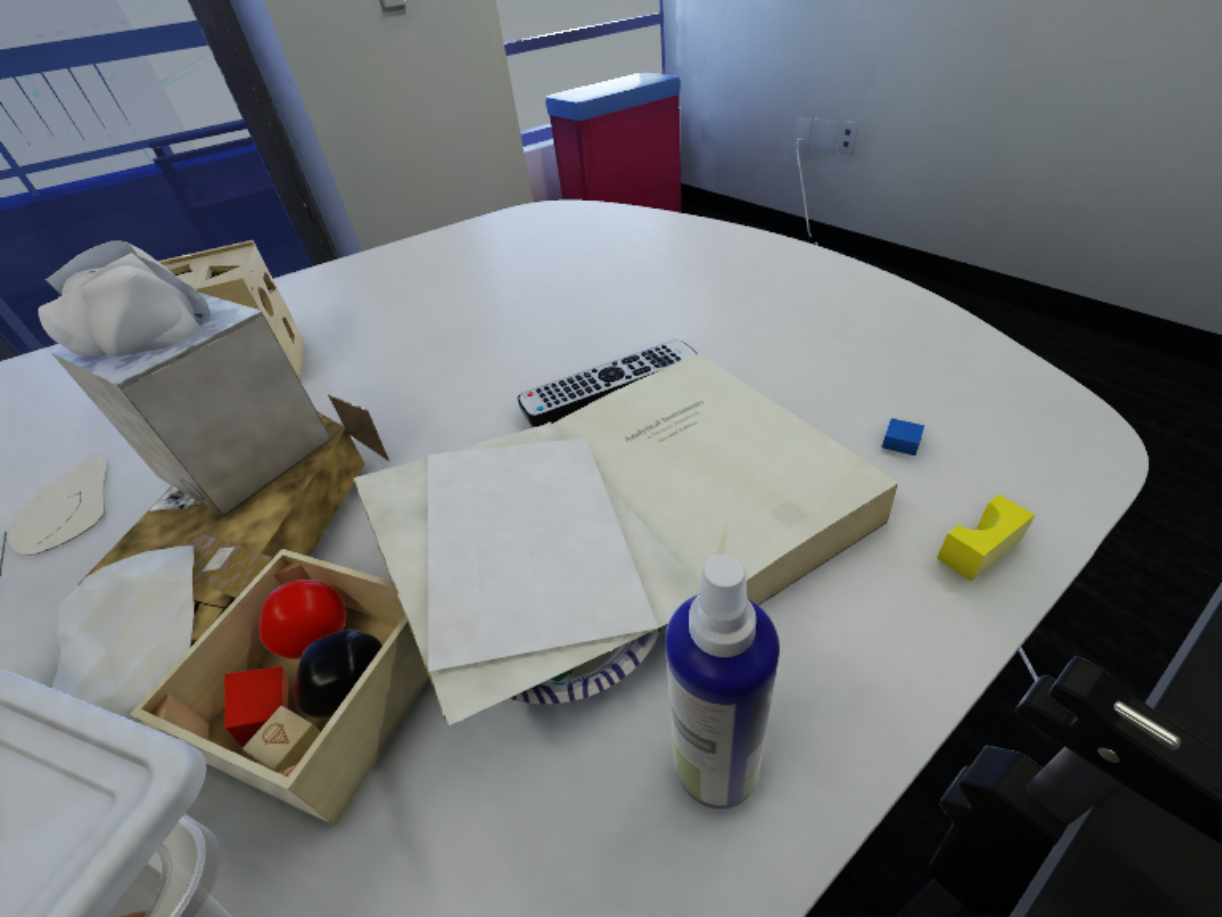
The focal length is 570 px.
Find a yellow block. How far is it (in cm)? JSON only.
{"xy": [974, 551], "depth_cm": 40.1}
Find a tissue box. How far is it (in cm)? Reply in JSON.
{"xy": [229, 381], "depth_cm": 44.6}
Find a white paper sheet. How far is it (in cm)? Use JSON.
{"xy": [522, 505], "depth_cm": 44.4}
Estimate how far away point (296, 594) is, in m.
0.401
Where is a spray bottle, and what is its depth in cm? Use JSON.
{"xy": [704, 747], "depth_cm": 27.2}
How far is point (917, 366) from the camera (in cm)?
61.9
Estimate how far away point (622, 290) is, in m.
0.832
